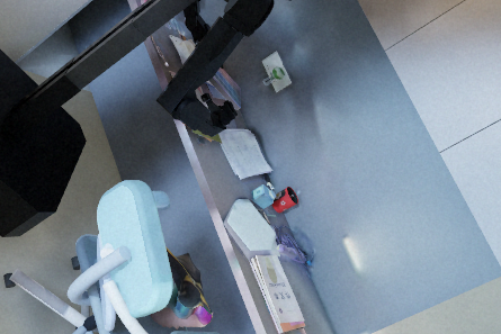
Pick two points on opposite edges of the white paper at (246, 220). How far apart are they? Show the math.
Actual span ≈ 21.8 cm
Edges: (234, 205), (269, 249)
Span in the image = √((269 - 234)² + (249 - 205)²) = 56 px
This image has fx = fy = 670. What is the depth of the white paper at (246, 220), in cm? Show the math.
Depth = focal length · actual span / span in the image = 670 · 21.8 / 56 = 260.8 cm
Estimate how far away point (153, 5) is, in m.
2.194
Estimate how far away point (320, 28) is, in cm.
295.3
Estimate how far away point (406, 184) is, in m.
2.661
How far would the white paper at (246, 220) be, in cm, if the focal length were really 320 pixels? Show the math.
Depth = focal length · actual span / span in the image = 320 · 21.8 / 56 = 124.6 cm
